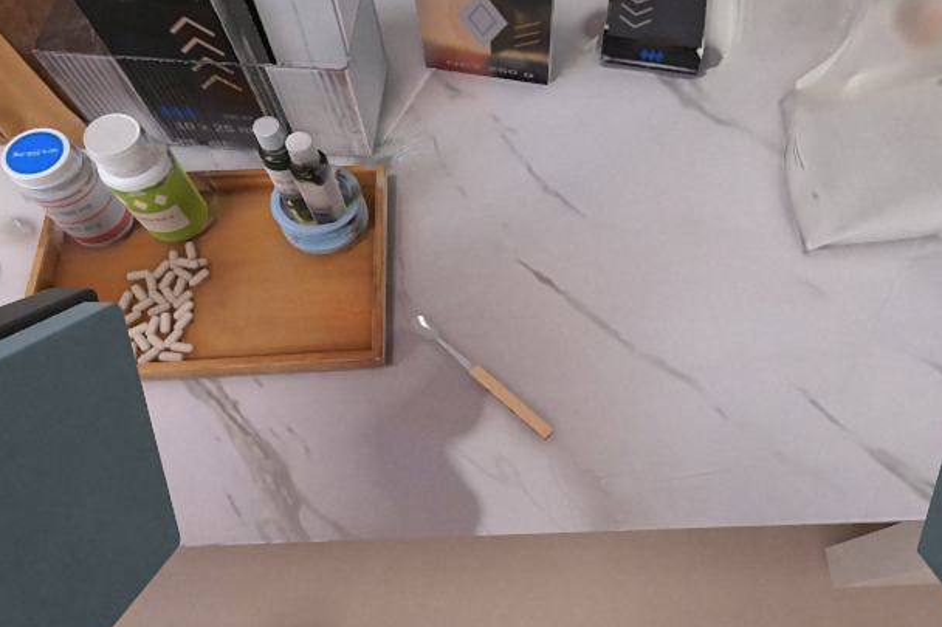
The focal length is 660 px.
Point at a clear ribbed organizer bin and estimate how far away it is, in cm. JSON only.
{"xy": [326, 95], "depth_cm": 55.8}
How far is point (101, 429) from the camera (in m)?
0.06
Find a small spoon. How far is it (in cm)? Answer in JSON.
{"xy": [428, 327], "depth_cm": 55.8}
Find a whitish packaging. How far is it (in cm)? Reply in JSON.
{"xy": [922, 84], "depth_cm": 54.0}
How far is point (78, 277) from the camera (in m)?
0.56
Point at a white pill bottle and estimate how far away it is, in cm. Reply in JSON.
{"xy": [110, 220], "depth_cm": 55.0}
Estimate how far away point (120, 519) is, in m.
0.06
